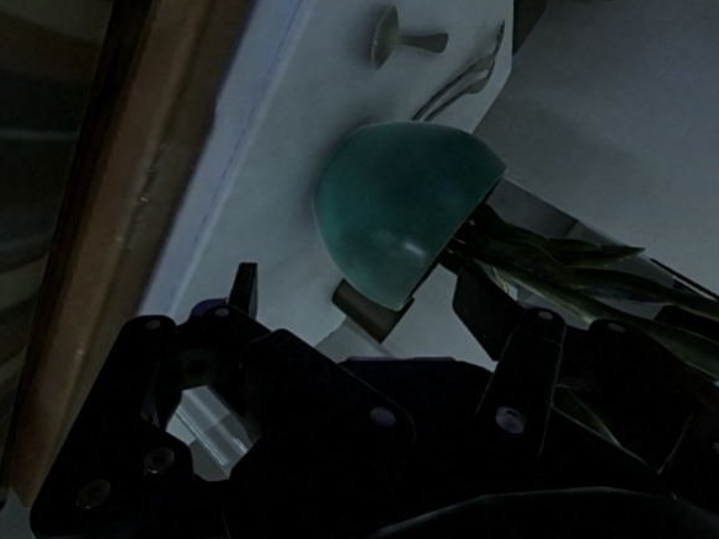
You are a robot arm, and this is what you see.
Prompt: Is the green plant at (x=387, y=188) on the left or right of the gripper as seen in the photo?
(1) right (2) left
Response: 1

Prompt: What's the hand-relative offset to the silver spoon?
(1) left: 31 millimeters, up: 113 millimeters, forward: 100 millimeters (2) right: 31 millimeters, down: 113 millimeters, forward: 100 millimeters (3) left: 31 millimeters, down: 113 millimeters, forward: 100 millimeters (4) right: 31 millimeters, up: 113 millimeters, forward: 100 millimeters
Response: 4

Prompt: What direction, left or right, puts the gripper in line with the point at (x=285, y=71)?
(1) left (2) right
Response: 1

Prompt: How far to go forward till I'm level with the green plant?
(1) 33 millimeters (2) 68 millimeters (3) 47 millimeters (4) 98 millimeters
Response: 2

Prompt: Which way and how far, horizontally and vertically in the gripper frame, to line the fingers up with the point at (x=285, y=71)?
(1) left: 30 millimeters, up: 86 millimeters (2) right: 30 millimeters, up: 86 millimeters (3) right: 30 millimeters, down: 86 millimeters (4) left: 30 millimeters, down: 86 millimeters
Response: 1

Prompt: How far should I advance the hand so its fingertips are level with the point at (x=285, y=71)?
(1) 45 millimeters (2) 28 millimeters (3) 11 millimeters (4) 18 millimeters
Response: 1

